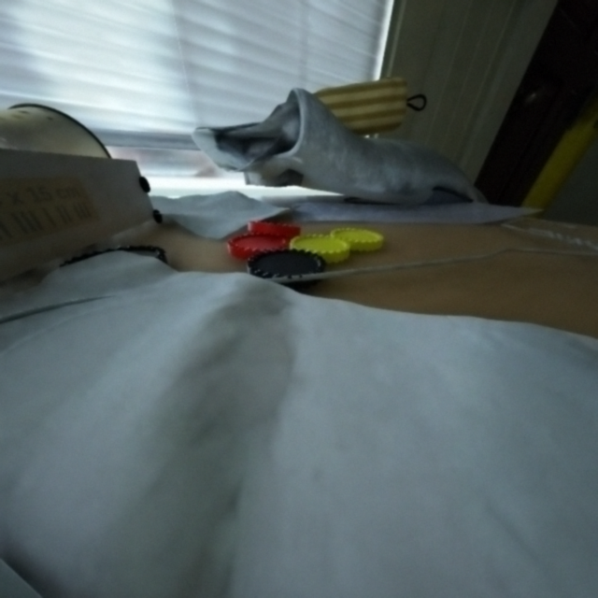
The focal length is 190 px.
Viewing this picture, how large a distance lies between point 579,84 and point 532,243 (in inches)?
57.39

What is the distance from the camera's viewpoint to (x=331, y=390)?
0.034 meters

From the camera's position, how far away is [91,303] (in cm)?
5.1

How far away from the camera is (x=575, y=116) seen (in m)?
0.505

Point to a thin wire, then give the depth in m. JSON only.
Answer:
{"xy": [359, 272], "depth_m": 0.070}

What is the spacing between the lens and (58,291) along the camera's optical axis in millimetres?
57

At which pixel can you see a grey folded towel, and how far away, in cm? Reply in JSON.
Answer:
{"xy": [354, 166], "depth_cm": 17.8}

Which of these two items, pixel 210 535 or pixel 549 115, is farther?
pixel 549 115

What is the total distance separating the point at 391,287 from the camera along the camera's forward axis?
2.95 inches

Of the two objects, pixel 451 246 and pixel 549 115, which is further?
pixel 549 115

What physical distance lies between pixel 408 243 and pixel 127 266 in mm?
150

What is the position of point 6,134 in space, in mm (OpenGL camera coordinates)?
(-211, 119, -137)

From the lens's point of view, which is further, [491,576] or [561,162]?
[561,162]

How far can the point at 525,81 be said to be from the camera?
0.640m

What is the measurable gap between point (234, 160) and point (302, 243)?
260 mm

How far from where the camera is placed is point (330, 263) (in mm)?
94

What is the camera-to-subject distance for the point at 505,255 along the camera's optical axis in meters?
0.113

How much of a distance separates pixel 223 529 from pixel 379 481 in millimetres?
19

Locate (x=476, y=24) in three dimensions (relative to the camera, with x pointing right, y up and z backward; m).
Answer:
(0.424, 0.656, -0.455)

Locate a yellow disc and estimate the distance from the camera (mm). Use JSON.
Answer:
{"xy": [329, 248], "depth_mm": 99}
